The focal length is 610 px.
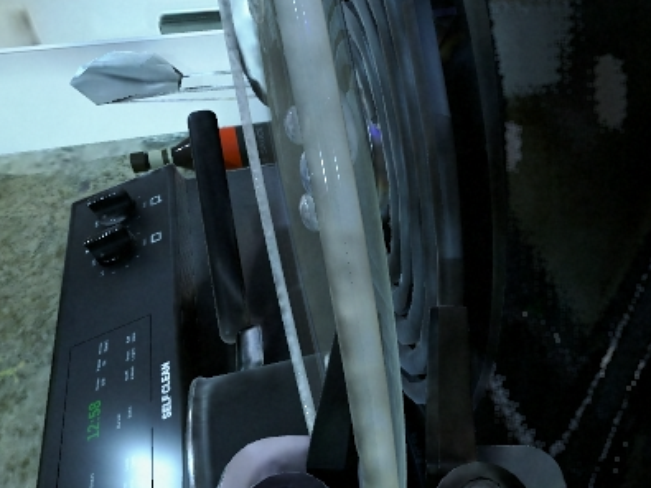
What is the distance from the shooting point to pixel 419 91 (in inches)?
5.17

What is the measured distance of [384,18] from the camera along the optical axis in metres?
0.153

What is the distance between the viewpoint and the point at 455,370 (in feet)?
0.300

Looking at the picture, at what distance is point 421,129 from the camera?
0.141 m

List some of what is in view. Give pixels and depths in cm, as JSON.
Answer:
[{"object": "stove knob", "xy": [104, 205], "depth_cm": 82.8}]

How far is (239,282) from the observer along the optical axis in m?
0.396

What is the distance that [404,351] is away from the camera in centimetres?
21.8

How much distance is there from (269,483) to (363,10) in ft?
0.444

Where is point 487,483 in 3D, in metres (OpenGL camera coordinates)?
(0.019, -0.029, -0.070)

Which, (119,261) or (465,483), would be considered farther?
(119,261)

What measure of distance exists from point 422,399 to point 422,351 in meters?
0.025

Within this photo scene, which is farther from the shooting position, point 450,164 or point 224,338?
point 224,338

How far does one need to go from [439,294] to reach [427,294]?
0.041 feet

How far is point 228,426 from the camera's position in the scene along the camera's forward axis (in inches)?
12.15

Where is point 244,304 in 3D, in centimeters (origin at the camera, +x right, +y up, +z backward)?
(-4.7, -3.7, -39.3)

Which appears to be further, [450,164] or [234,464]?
[450,164]

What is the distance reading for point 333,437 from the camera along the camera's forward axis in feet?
0.273
